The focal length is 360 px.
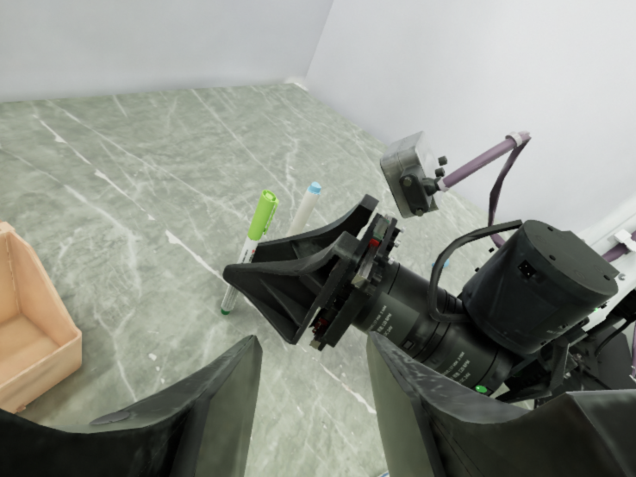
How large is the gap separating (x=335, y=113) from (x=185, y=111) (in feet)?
1.288

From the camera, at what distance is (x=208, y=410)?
7.8 centimetres

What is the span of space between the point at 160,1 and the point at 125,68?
107 mm

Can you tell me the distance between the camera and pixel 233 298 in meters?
0.321

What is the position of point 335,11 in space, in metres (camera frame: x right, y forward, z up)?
(0.042, 0.862, 0.543)

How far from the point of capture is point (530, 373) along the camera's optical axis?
25.3 centimetres

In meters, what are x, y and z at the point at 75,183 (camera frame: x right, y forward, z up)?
(-0.260, 0.385, 0.059)

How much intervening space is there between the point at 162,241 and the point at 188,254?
30 mm

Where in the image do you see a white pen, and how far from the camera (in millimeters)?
(298,226), 354 millimeters

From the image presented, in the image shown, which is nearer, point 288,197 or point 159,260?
point 159,260

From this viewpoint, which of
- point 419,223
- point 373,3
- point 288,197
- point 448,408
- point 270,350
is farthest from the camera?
point 373,3

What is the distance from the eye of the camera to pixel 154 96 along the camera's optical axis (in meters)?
0.588

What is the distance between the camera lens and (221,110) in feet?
2.106

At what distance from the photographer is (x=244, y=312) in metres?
0.348

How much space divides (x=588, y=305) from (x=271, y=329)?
25.2 cm

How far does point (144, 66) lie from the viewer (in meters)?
0.556

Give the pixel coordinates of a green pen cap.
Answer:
(253,232)

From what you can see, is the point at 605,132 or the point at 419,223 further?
the point at 605,132

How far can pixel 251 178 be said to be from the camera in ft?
1.711
